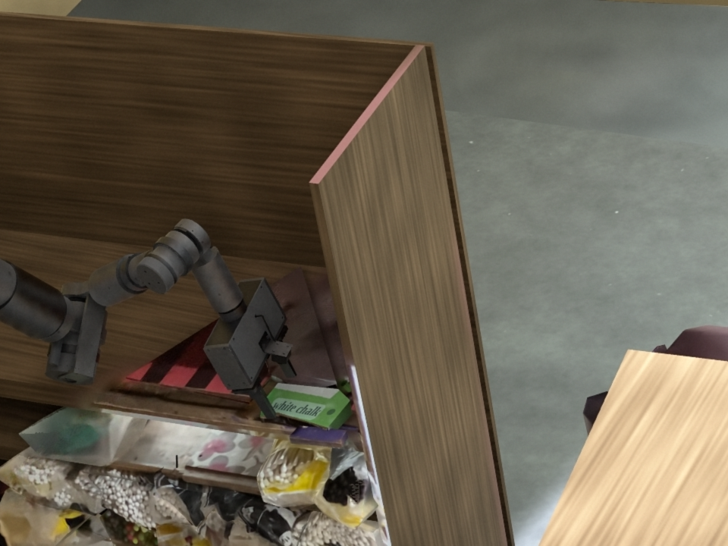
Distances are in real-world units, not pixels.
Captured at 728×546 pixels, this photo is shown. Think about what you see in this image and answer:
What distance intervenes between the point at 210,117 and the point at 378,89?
31.9 cm

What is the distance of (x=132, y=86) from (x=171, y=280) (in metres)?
0.584

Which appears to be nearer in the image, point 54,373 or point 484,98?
point 54,373

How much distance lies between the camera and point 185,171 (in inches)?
148.00

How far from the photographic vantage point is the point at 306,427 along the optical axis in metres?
3.385

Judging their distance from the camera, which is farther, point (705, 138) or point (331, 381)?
point (705, 138)

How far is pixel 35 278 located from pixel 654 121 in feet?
6.797

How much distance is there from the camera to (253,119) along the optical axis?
11.923ft

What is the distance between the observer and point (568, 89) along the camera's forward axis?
5.240 m

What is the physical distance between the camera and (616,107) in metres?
5.142

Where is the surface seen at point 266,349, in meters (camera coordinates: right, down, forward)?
(-0.142, 0.111, 3.362)

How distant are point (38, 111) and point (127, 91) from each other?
19.3cm

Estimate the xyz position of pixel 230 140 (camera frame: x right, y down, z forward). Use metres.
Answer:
(-0.213, -0.211, 3.680)

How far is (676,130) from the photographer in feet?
16.467

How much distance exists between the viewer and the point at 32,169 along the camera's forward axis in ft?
12.798

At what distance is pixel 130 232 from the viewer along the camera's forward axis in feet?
12.769

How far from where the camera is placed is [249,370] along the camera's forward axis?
3324mm

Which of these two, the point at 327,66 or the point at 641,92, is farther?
the point at 641,92

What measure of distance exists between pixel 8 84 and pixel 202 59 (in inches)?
15.38

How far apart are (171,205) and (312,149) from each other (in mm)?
318

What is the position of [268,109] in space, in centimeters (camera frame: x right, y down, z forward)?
(-15.0, -25.6, 361.0)
